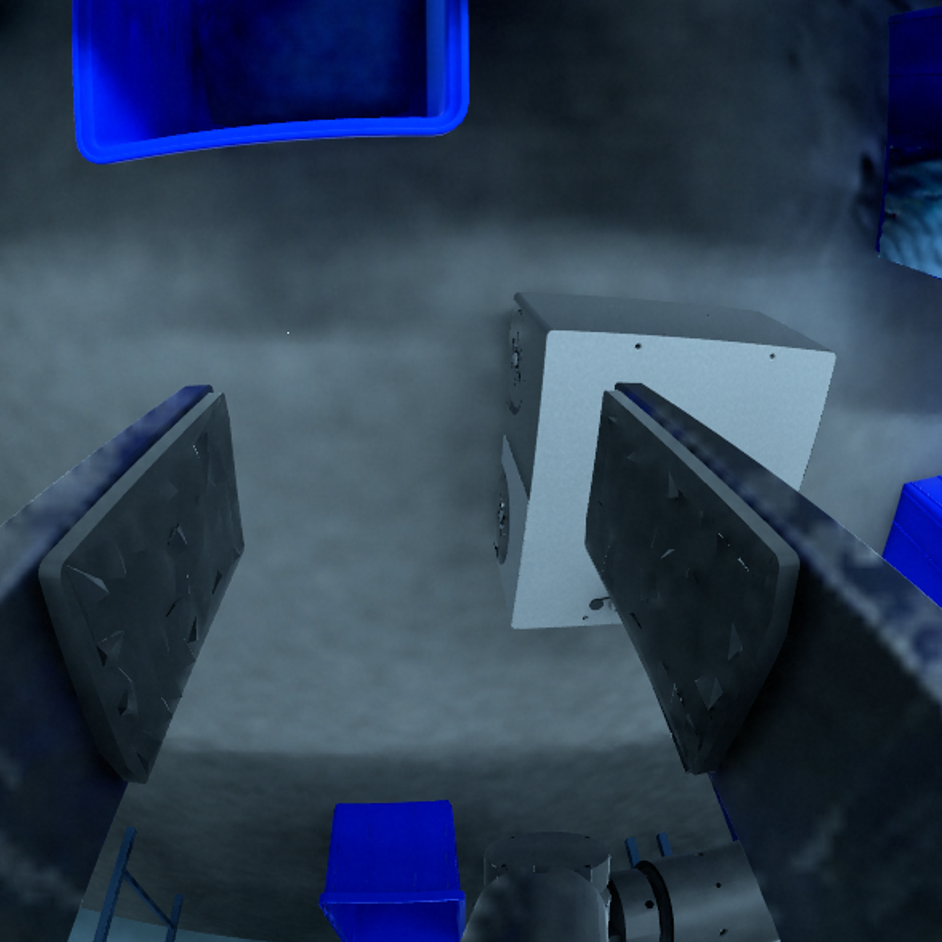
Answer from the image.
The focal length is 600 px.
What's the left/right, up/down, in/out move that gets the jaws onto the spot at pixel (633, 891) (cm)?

14.9 centimeters right, 34.3 centimeters down and 9.6 centimeters forward to reach the spot at pixel (633, 891).

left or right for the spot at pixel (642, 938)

Hmm, right.

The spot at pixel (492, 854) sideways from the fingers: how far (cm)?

Approximately 5.7 centimeters right.

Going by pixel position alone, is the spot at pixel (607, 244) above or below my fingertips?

In the frame, the spot at pixel (607, 244) is above the fingertips.

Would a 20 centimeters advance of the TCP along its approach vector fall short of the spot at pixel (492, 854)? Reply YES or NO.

NO

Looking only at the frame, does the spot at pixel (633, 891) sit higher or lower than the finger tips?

The spot at pixel (633, 891) is lower in the frame.

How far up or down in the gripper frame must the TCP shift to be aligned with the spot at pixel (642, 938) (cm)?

Nudge it 35.1 centimeters down.

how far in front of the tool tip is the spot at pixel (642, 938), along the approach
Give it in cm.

6.2 centimeters more.

